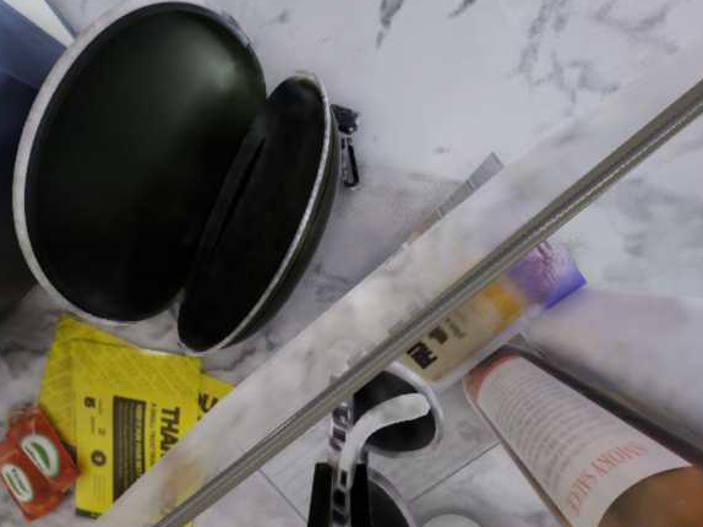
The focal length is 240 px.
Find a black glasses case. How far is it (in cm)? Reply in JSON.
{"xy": [228, 172], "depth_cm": 14.2}
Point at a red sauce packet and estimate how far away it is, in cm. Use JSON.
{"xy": [25, 433], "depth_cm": 18.3}
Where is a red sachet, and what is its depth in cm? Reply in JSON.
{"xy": [5, 463], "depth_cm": 18.9}
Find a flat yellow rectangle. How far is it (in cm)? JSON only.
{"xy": [63, 409], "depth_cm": 18.6}
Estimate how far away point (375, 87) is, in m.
0.147
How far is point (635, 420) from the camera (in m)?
0.079
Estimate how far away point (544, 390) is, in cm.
10.2
